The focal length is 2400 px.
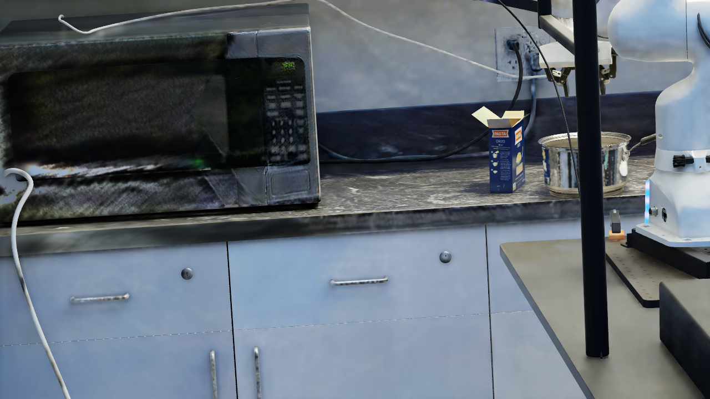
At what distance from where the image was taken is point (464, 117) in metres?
5.05

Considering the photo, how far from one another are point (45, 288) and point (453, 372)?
0.78 m

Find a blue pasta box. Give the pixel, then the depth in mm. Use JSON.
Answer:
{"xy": [513, 135], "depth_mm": 4563}

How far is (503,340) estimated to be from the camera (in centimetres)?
453.6

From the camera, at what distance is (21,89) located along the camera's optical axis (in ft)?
14.66

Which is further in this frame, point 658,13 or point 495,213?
point 495,213

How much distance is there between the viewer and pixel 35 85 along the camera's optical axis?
4469 millimetres

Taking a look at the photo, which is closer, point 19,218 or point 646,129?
point 19,218

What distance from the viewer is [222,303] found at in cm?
449.4

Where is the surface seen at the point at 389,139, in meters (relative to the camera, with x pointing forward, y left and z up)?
(5.046, -0.072, 0.125)

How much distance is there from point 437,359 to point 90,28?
938 mm

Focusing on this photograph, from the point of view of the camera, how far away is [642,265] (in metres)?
3.89

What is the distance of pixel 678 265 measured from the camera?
3.84 meters

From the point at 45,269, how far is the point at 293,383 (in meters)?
0.51

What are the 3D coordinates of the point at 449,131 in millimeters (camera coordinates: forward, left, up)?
(5050, -199, 143)

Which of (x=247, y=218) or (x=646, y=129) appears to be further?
(x=646, y=129)

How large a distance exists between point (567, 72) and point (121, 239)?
2.913ft

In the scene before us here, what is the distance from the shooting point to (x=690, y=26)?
3.86m
